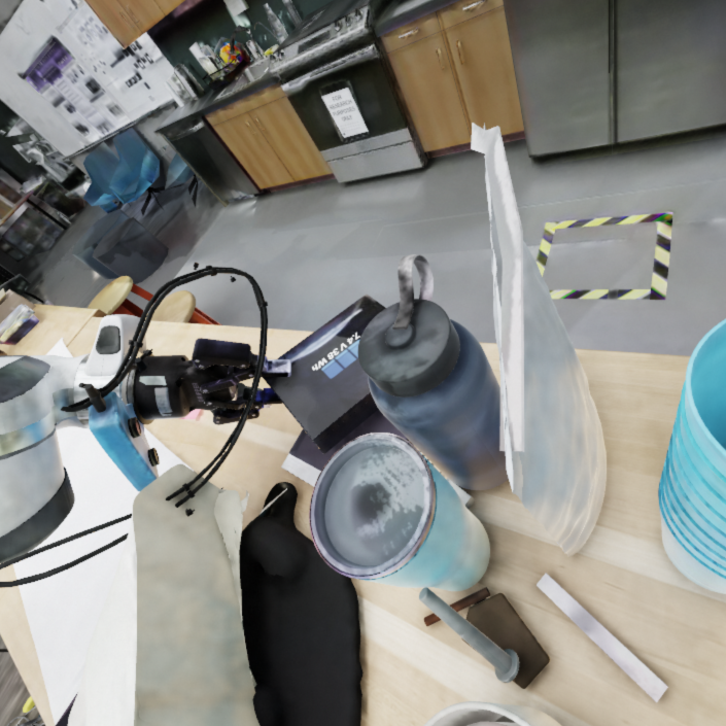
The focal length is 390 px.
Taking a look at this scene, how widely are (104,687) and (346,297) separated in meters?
2.11

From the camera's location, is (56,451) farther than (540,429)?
Yes

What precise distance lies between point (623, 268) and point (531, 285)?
1687mm

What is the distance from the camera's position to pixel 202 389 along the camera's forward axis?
0.45 metres

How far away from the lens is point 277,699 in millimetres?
354

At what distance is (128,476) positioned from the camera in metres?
0.41

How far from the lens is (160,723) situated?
270 mm

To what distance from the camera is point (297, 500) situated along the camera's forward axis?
48.7cm

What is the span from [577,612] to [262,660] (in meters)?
0.29

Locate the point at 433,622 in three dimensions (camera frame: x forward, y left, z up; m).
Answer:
(0.345, -0.062, -0.227)

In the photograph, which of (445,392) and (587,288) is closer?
(445,392)

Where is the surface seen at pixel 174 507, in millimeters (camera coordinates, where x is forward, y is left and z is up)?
(388, 185, -141)

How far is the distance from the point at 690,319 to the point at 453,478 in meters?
1.46

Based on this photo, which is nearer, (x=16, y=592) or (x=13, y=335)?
(x=16, y=592)

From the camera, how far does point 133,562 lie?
313 mm

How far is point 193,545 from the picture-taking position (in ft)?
1.25

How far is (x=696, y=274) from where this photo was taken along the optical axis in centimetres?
140.1
